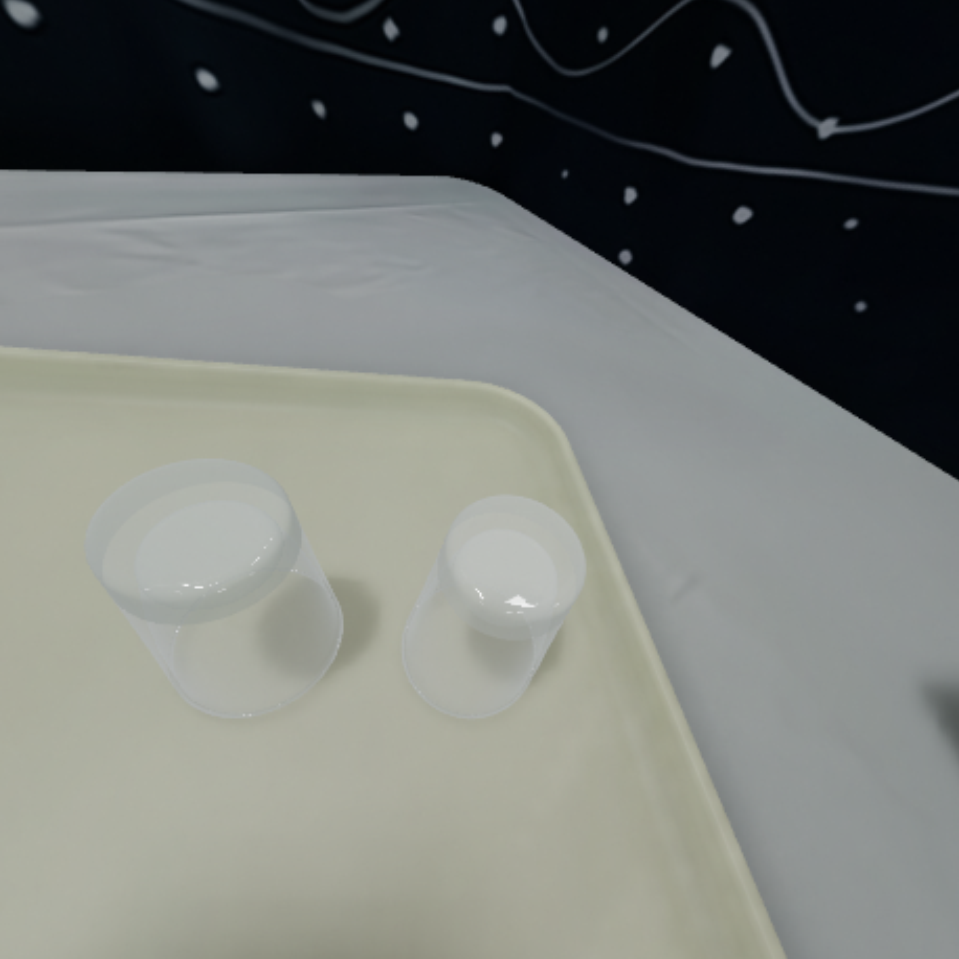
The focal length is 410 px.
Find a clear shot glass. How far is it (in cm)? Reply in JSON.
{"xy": [461, 625], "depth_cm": 6.6}
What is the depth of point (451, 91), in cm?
29.7
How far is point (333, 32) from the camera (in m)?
0.25
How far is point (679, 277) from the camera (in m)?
0.28
